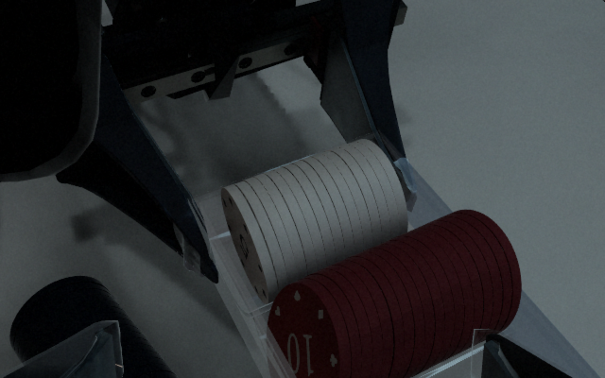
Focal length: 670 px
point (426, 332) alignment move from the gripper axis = Right 3.3 cm / down 2.3 cm
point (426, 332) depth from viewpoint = 17.6 cm
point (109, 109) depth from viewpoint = 22.0 cm
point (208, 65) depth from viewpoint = 25.5 cm
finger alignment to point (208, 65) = Left 3.6 cm / up 3.1 cm
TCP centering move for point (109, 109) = Left 6.3 cm / up 2.3 cm
